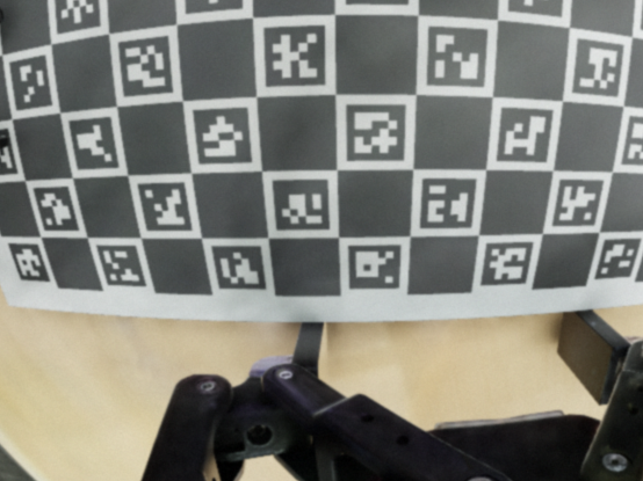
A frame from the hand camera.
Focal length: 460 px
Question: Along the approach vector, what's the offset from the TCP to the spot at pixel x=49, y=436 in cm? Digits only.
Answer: 0.8

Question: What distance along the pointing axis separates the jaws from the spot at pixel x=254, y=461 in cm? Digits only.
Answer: 0.7

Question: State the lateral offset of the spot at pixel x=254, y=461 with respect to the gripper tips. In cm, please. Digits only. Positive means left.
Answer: 8.1

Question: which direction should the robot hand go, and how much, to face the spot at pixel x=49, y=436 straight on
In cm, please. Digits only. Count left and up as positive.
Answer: 19.9, -8.1

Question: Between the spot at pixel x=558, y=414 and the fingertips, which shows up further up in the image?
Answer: the fingertips

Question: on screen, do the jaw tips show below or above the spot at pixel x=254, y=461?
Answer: above

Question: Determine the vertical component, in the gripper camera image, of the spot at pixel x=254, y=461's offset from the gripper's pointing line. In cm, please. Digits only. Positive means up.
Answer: -7.8

